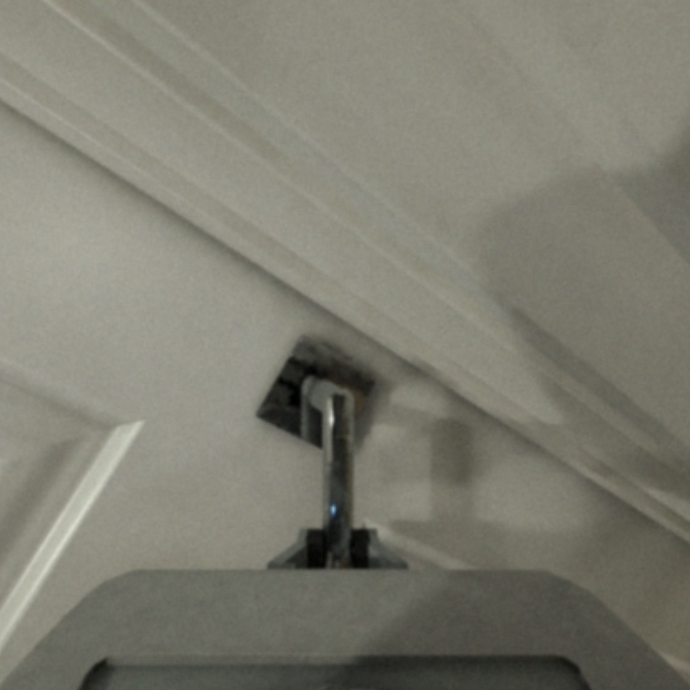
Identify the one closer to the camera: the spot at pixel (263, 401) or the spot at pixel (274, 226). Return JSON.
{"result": "spot at pixel (274, 226)"}

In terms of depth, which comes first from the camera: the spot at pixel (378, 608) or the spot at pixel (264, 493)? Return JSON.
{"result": "spot at pixel (378, 608)"}

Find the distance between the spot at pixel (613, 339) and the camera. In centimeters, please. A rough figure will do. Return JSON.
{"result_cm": 14}

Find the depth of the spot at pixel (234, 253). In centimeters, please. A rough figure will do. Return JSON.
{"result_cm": 20}

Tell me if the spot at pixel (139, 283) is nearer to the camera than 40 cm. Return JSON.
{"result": true}

